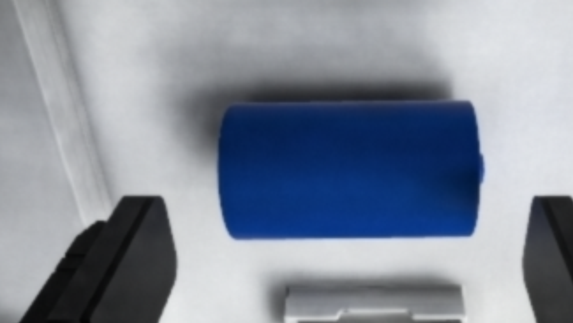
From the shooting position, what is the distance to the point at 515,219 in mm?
173

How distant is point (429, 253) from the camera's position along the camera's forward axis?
0.183 meters

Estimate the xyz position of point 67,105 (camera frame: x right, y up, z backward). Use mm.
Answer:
(-54, 14, -167)

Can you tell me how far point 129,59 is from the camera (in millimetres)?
163

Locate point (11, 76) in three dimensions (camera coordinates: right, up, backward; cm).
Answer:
(-6.2, 1.9, -15.4)

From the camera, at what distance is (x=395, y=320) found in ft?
0.649

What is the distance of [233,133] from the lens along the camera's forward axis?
0.466 feet

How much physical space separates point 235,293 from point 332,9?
3.79 inches

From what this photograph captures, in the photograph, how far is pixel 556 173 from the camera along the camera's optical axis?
164 mm

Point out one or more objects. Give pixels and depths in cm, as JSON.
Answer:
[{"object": "large blue cylinder", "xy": [438, 154], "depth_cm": 13.3}]

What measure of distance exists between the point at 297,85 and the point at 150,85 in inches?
1.46

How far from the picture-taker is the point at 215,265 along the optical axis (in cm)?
19.5

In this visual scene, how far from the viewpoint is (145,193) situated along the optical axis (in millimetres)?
184
